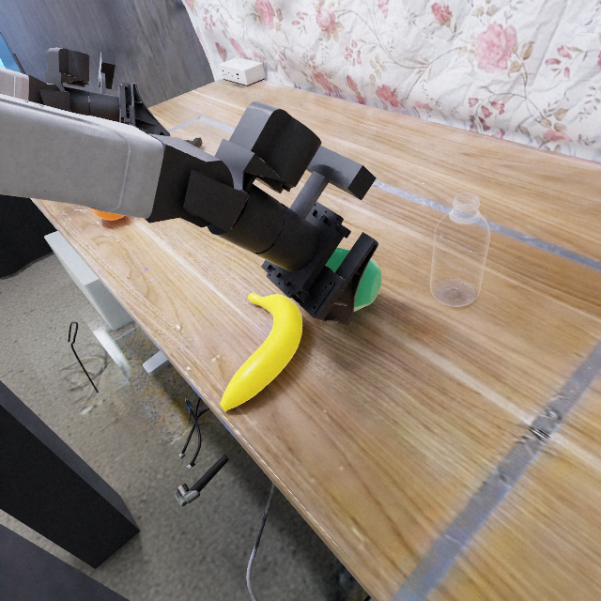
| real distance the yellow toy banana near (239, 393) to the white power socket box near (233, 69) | 1.12 metres |
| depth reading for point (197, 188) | 0.32 metres |
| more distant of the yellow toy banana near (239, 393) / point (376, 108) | point (376, 108) |
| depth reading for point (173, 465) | 1.40 metres |
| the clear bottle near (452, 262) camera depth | 0.49 metres |
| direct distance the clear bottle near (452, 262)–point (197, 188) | 0.30 metres |
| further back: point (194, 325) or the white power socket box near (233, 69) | the white power socket box near (233, 69) |
